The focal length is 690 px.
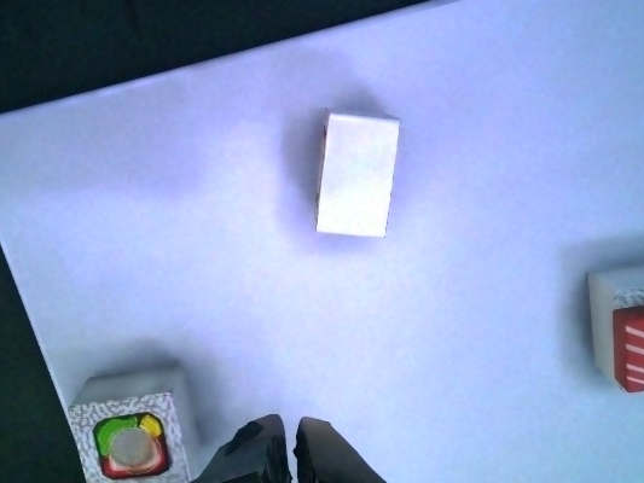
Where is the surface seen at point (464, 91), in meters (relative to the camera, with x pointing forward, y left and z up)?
(0.233, -0.048, 0.050)

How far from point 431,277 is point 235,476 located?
135 mm

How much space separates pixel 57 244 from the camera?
244 millimetres

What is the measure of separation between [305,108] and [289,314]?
0.07 meters

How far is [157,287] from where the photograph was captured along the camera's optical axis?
0.816ft

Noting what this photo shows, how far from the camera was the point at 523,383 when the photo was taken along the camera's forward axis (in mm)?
261

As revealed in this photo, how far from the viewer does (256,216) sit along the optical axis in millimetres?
243

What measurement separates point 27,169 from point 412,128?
13.4 centimetres

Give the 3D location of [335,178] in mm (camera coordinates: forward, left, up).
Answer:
(201, -4, 18)

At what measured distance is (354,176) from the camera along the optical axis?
0.660 feet

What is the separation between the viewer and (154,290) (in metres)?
0.25

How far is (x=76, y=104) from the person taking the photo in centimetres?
23.2

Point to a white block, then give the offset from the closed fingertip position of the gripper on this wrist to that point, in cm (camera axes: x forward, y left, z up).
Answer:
(361,205), offset (4.0, -1.9, 5.6)

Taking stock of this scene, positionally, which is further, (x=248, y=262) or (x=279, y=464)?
(x=248, y=262)

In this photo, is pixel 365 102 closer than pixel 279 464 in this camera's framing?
No

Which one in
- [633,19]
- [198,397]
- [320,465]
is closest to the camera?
[320,465]

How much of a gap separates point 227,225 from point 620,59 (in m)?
0.14

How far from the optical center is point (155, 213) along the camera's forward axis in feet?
0.79
